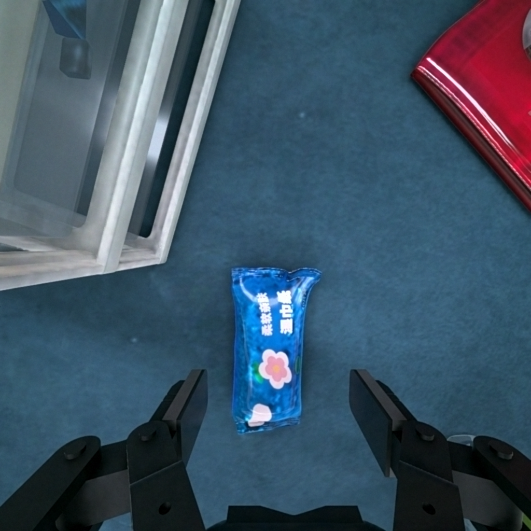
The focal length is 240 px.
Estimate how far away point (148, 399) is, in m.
0.20
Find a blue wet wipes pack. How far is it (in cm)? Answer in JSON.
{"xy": [269, 289], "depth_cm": 16.4}
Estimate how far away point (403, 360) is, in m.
0.20
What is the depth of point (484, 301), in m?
0.19
